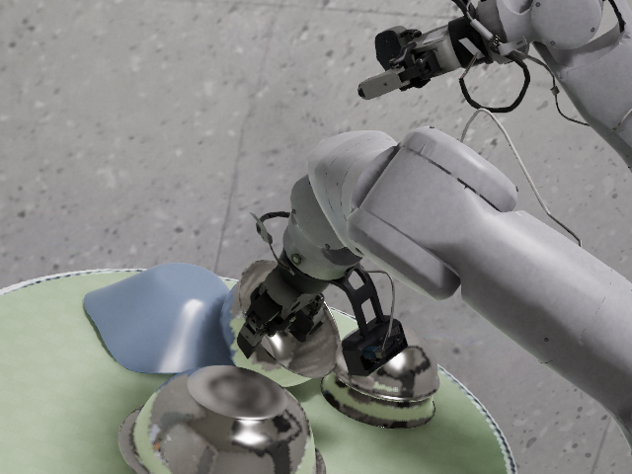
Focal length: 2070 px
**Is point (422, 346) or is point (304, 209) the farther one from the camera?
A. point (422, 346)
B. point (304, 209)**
A

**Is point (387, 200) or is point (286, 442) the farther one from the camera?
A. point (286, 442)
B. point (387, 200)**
A

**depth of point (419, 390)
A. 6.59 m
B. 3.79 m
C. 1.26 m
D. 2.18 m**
D

